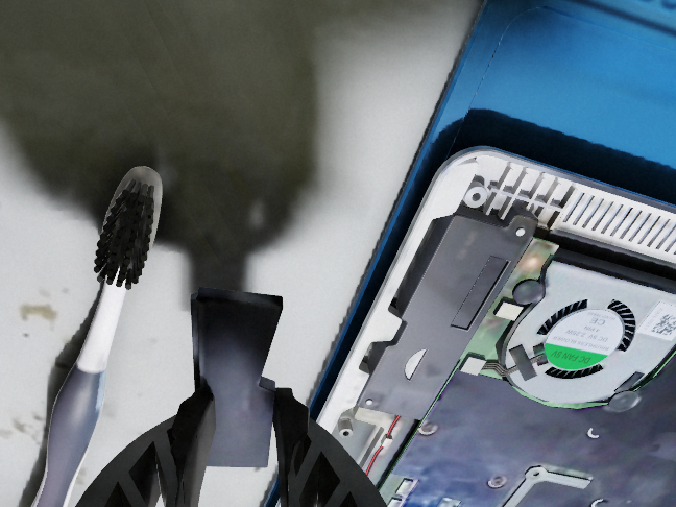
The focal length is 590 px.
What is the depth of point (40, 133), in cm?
15.5
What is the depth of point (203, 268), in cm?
17.8
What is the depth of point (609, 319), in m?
0.172
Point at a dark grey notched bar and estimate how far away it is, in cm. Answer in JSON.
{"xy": [234, 317], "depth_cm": 13.4}
